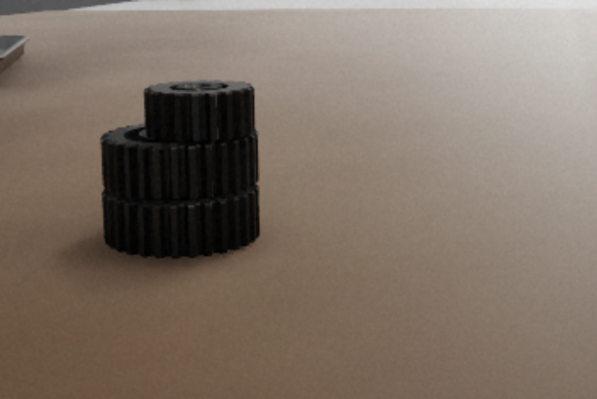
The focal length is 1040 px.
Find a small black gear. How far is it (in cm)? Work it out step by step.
Pixel: (234, 104)
Edges: (144, 111), (253, 111)
Apparent size = 253 - 144 = 109 px
Physical size ≈ 2.2 cm
Depth = focal length × physical size / apparent size = 1040 × 2.2 / 109 = 21.0 cm
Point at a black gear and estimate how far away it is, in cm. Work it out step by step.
Pixel: (163, 172)
Edges: (101, 162), (259, 162)
Apparent size = 259 - 101 = 158 px
Physical size ≈ 3.2 cm
Depth = focal length × physical size / apparent size = 1040 × 3.2 / 158 = 21.1 cm
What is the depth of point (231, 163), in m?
0.206
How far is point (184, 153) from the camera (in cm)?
20.2
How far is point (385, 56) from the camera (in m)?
0.560
